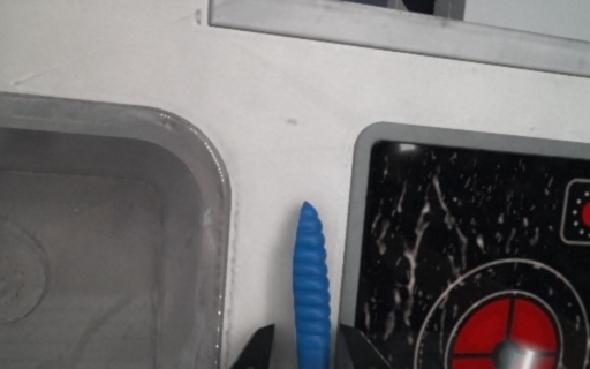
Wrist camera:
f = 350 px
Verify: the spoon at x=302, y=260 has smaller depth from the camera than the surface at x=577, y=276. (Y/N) Y
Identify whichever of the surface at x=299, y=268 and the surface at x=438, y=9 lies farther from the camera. I think the surface at x=438, y=9.
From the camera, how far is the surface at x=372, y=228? It's about 156 mm away.
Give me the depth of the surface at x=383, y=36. Maybe 155 mm.
